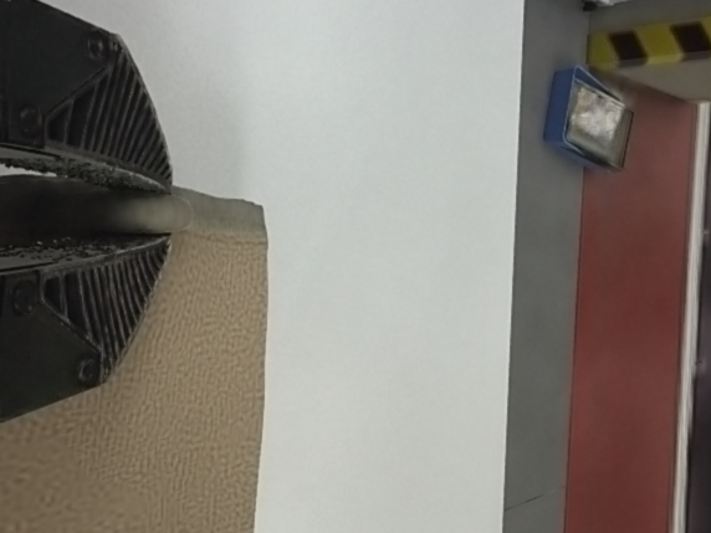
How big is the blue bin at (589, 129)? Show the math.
True size ~ 23.2 cm
Edges: (580, 163), (597, 80)
Apparent size = sqrt((597 - 580)**2 + (163 - 80)**2) = 85 px
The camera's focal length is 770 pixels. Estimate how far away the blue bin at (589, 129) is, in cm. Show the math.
Distance = focal length * true size / apparent size = 770 * 23.2 / 85 = 210.2 cm
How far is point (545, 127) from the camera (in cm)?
205.4
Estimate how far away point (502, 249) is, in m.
0.562
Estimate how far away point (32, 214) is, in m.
0.183
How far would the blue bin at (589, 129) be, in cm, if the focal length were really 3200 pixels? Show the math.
Distance = focal length * true size / apparent size = 3200 * 23.2 / 85 = 873.4 cm
